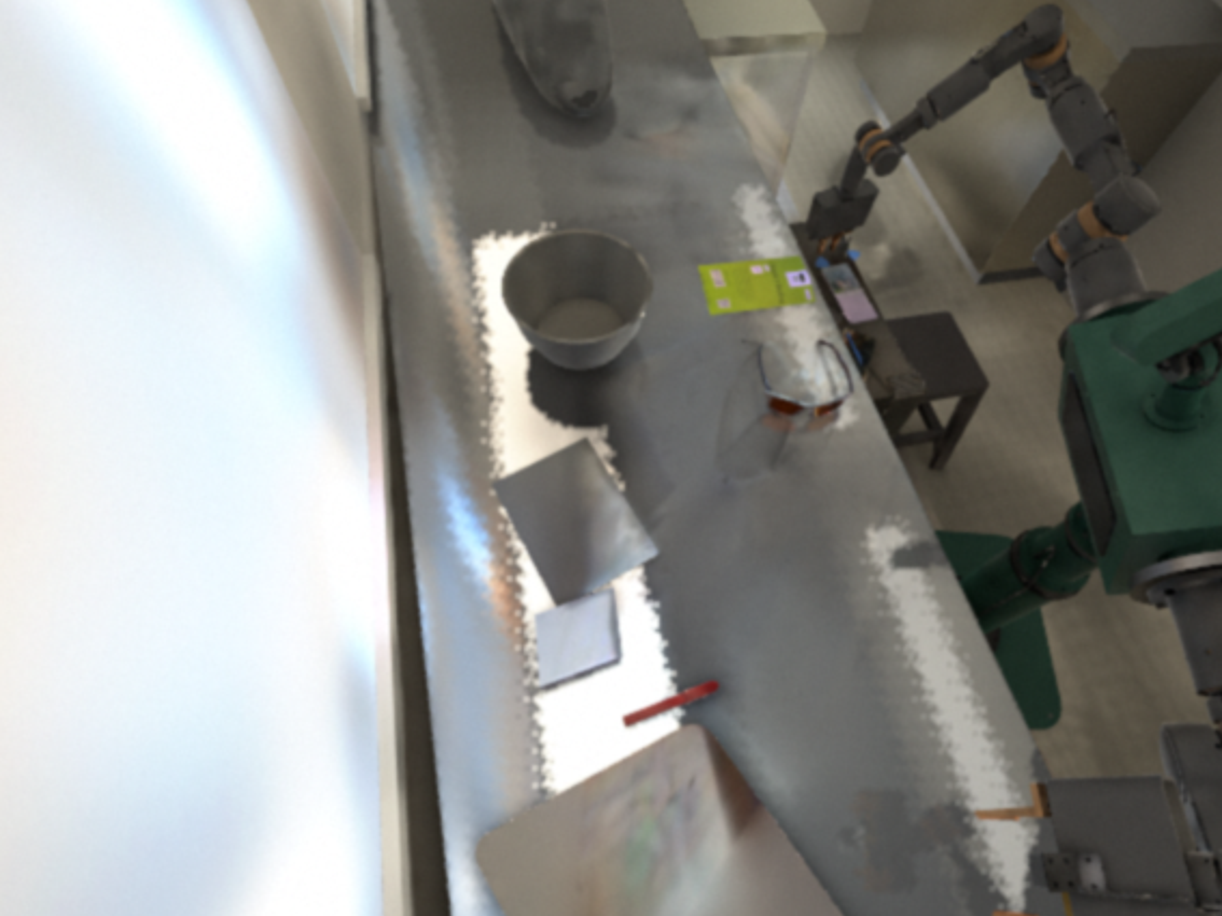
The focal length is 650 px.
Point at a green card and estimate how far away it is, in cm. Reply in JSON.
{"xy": [779, 285], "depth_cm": 116.4}
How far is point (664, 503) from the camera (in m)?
0.964
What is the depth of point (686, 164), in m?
1.299
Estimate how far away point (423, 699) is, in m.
0.973
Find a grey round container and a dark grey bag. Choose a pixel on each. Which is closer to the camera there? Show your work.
Grey round container: at (572, 279), depth: about 109.6 cm
Dark grey bag: at (565, 9), depth: about 128.3 cm
Compare the depths: 109.6 < 128.3
Closer: grey round container
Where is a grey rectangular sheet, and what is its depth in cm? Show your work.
Location: (563, 514)
Edge pixels: (524, 547), (622, 495)
Apparent span = sqrt((622 - 524)^2 + (547 - 495)^2) = 111 px
Real span: about 15.9 cm
Depth = focal length * real span / apparent span = 650 * 15.9 / 111 = 93.1 cm
